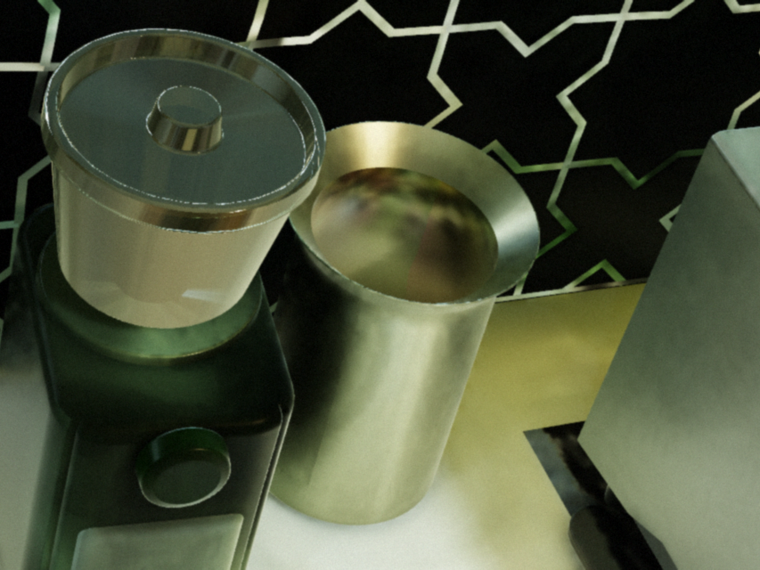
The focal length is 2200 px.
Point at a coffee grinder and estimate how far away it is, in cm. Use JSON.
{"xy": [173, 414], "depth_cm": 97.1}
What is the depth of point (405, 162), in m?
1.132
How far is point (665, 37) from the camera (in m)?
1.215
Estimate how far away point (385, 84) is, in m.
1.153
